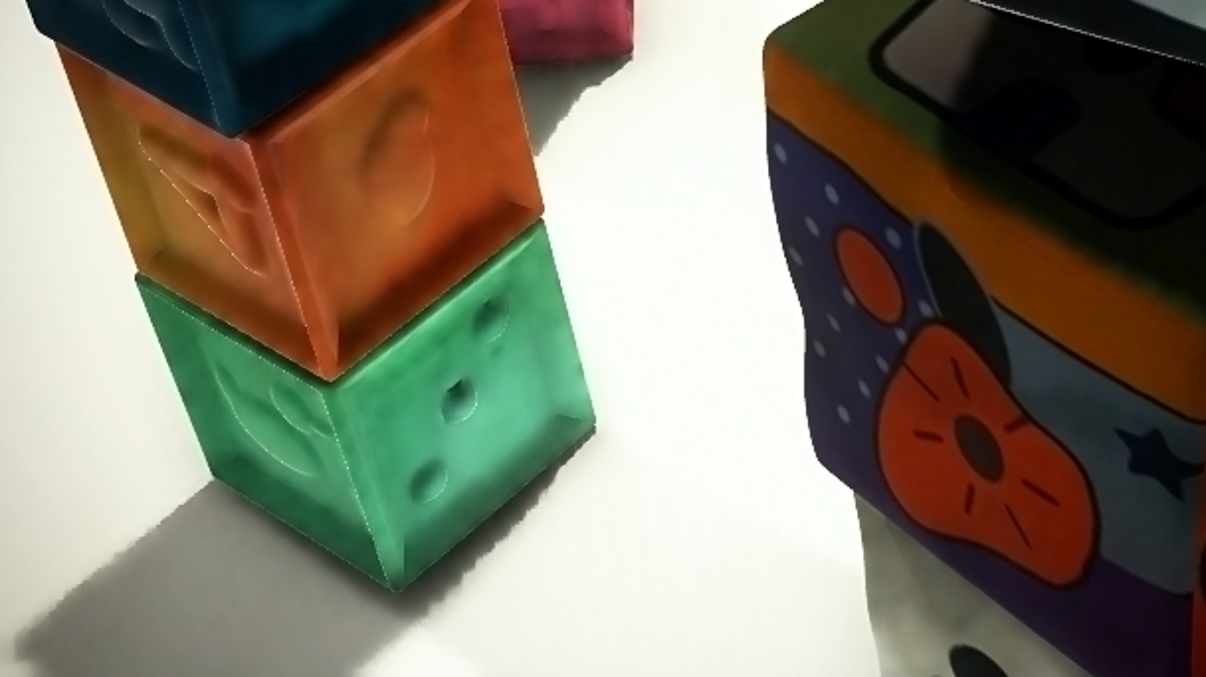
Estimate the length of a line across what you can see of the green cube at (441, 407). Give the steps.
Real span: about 7.5 cm
Edges: (198, 441), (587, 387)
Apparent span = sqrt((587 - 198)^2 + (441 - 387)^2) = 393 px
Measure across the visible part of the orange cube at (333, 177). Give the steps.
Real span: about 7.5 cm
Edges: (121, 227), (528, 133)
Apparent span = sqrt((528 - 121)^2 + (227 - 133)^2) = 418 px
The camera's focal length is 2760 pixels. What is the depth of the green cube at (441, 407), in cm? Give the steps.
Distance = focal length * real span / apparent span = 2760 * 7.5 / 393 = 52.7 cm
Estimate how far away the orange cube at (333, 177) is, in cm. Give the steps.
Distance = focal length * real span / apparent span = 2760 * 7.5 / 418 = 49.5 cm
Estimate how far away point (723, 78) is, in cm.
61.0
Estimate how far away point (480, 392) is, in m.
0.51
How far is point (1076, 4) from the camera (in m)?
0.30
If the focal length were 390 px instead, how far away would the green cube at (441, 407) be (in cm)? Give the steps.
Distance = focal length * real span / apparent span = 390 * 7.5 / 393 = 7.4 cm
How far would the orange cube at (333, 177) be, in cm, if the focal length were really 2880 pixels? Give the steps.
Distance = focal length * real span / apparent span = 2880 * 7.5 / 418 = 51.7 cm
